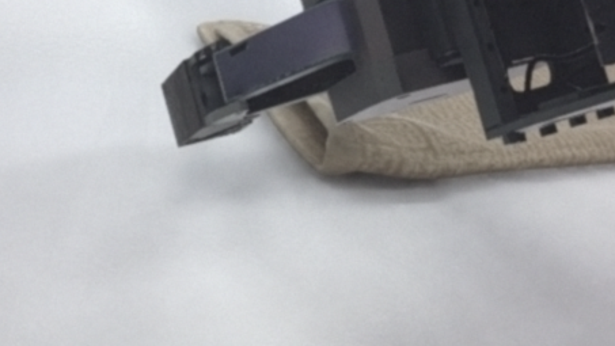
Along the camera's viewing axis, the point at (8, 301) is 11.5 inches out.
The depth of the point at (239, 343) is 12.3 inches.
The range from the camera to the point at (151, 261) is 13.2 inches.
The distance of the point at (247, 145) from the point at (239, 343) is about 5.6 inches.
The point at (478, 95) lies at roughly 9.9 inches from the camera.
